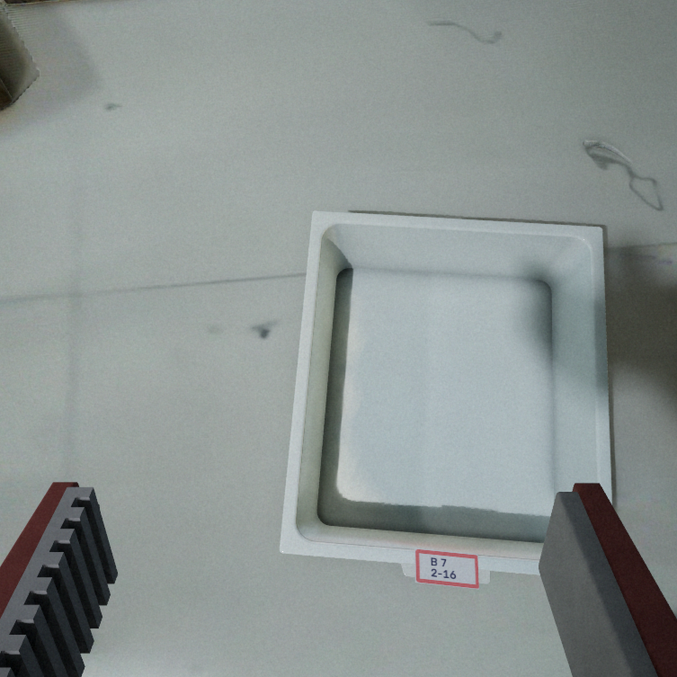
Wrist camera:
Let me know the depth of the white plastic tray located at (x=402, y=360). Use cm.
60.9 cm

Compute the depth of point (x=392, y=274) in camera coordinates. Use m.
0.633 m

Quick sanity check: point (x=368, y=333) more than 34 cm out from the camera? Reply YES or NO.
YES

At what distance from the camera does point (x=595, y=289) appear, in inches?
21.1 in

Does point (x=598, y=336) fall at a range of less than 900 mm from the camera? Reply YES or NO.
YES

